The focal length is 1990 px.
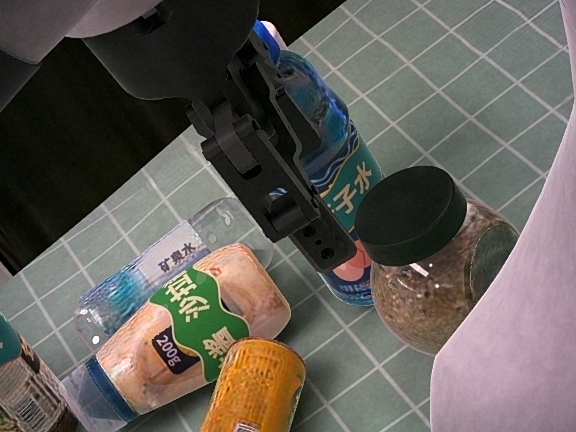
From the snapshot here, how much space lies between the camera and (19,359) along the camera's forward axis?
4.056 ft

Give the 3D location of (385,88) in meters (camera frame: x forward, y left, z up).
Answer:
(1.378, -0.067, 0.088)

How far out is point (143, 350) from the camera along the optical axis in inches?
48.08

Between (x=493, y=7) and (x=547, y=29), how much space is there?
59 millimetres

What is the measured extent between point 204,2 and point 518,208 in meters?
0.424

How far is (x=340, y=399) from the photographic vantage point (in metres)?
1.185

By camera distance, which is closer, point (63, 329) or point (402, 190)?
point (402, 190)

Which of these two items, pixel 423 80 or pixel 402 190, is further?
pixel 423 80

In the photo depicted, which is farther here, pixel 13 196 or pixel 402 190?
pixel 13 196

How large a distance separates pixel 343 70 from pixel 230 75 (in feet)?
1.781

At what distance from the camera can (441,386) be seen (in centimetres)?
58.5

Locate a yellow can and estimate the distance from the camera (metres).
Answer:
(270,389), 1.158 metres

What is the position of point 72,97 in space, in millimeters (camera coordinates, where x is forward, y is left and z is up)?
(1744, 188, 104)

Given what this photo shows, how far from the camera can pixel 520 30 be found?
1.354 m

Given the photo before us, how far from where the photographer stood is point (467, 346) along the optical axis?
0.576 metres

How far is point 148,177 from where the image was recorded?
4.730 feet

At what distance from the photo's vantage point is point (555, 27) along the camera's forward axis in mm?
1338

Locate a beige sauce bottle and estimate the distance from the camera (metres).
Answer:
(211, 317), 1.219 metres

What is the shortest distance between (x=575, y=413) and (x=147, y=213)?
0.886m
